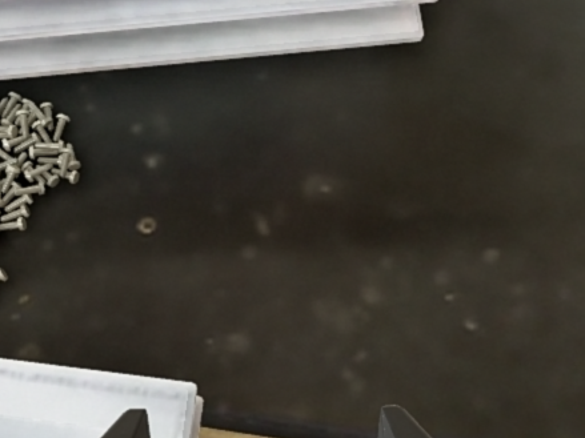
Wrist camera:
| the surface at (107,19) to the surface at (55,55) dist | 2.6 cm |
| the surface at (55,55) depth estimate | 21.3 cm |
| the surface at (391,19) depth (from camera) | 22.1 cm |
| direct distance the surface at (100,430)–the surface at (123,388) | 1.1 cm |
